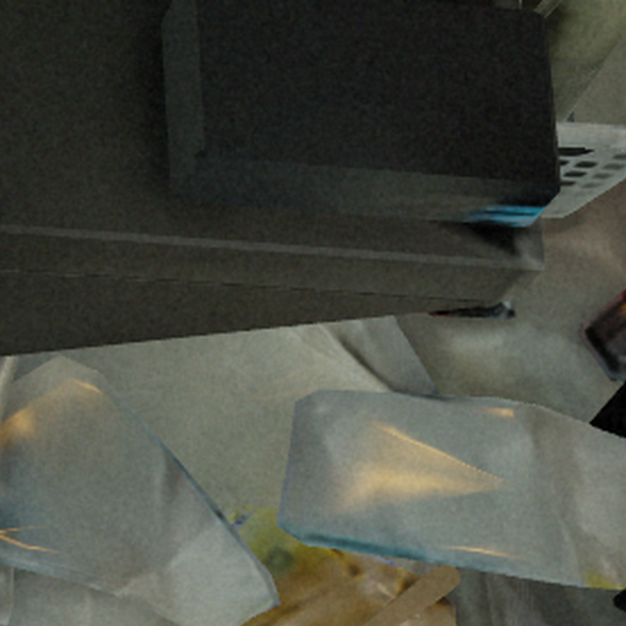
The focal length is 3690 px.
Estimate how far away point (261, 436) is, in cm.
150.4
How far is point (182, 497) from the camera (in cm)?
145.5
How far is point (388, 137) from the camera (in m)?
1.13
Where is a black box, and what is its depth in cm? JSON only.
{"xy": [343, 71], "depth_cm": 112.7}
